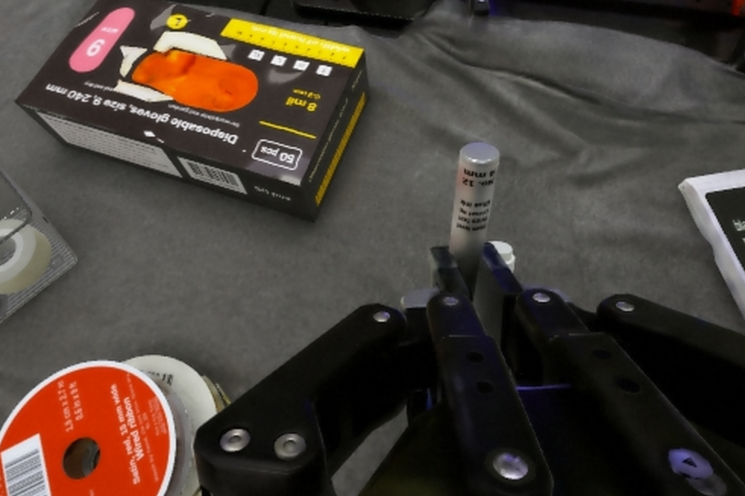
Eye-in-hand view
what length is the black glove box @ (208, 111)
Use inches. 9.8
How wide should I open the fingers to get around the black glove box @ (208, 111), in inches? 5.5
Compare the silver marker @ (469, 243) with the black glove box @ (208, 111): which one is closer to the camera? silver marker
